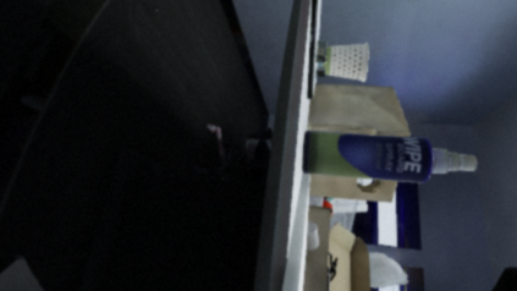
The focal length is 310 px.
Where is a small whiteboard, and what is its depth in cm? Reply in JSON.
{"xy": [314, 23], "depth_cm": 35.4}
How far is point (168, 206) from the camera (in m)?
1.27
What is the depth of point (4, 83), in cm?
78.2
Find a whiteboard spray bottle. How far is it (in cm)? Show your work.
Position in the image: (334, 154)
Endpoints: (366, 178), (369, 135)
Span in pixels = sqrt((369 - 366)^2 + (178 - 135)^2) = 43 px
Real span ≈ 4.7 cm
Distance from the camera = focal length * real span / span in pixels = 310 * 4.7 / 43 = 33.9 cm
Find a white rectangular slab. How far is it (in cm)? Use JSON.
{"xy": [291, 284], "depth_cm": 18.7}
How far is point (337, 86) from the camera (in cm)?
54.3
